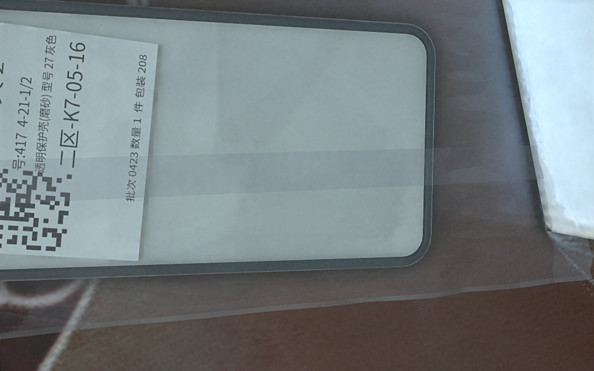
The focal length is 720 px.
**Question:** In this picture, how far from the camera is the spot at pixel 199,356, in cm?
**Answer:** 22 cm

**Question:** Find the real distance, not the image one, between the spot at pixel 245,363 and the spot at pixel 567,299. [cm]
**Answer:** 12 cm

**Question:** What distance separates the spot at pixel 567,299 from the camera, in cm?
**Answer:** 25 cm

